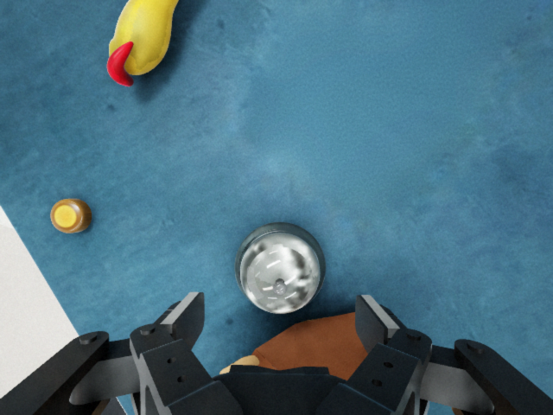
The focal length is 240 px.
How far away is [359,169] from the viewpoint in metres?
0.21

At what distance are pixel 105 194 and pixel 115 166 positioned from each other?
27 mm

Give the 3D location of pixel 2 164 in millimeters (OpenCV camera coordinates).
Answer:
(-248, -39, 220)

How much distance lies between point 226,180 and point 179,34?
0.13 metres

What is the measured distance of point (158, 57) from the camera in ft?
0.64

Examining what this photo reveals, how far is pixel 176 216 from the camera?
220 mm

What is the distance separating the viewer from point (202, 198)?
21.8 cm

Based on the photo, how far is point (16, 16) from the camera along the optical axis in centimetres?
21.3

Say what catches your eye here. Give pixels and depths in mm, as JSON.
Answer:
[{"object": "yellow rubber chicken", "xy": [131, 41], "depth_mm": 180}, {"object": "silver dome call bell", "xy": [271, 272], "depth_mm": 180}]

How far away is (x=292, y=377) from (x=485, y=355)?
6.6 cm

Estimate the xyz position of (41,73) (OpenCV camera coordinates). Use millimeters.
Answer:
(-208, -118, 215)

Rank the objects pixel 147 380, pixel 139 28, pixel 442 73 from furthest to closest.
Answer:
pixel 442 73
pixel 139 28
pixel 147 380

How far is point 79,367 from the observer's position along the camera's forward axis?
7.4 centimetres

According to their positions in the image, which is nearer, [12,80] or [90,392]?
[90,392]

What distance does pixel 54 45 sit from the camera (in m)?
0.21

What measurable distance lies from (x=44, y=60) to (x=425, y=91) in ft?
1.10

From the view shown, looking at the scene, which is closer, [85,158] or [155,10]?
[155,10]

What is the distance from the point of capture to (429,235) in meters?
0.22
